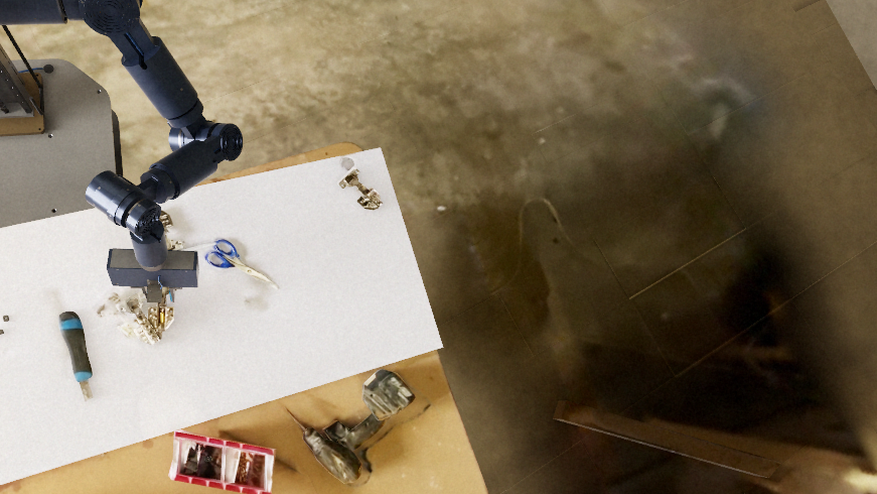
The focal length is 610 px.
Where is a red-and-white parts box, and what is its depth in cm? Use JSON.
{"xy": [225, 465], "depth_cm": 121.2}
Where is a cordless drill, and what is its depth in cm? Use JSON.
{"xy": [380, 394], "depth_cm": 130.2}
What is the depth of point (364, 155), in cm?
149.7
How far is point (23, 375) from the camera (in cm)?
122.6
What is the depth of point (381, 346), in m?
1.39
